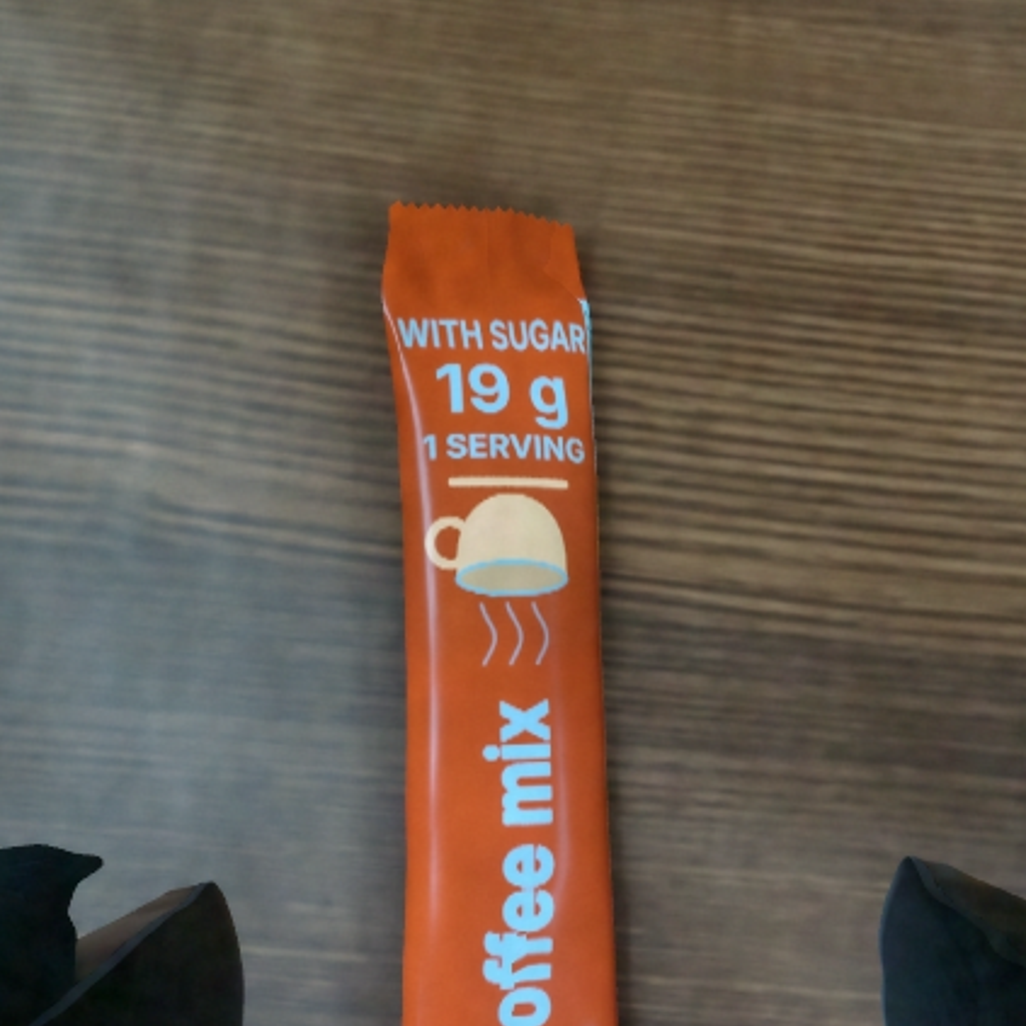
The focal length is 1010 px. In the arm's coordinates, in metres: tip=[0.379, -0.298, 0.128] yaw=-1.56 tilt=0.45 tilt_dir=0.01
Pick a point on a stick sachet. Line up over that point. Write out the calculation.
Stick sachet: pixel (493, 932)
Where the gripper would land: (541, 858)
Error right in the image ≈ -0.006 m
Error up in the image ≈ -0.009 m
Image right, in the arm's axes = (cos(yaw), sin(yaw)) = (cos(-1.56), sin(-1.56)) = (0.011, -1.000)
Image up, in the arm's axes = (-sin(yaw), cos(yaw)) = (1.000, 0.011)
Move = error right * image right + error up * image up = -0.006 * (0.011, -1.000) + (-0.009) * (1.000, 0.011) = (-0.009, 0.006) m
New position = tip + move = (0.379, -0.298) + (-0.009, 0.006) = (0.370, -0.292) m
Distance to move = sqrt((-0.009)^2 + 0.006^2) = 0.011 m
Already lined up (within 0.02 m)? 0.011 < 0.02, so yes
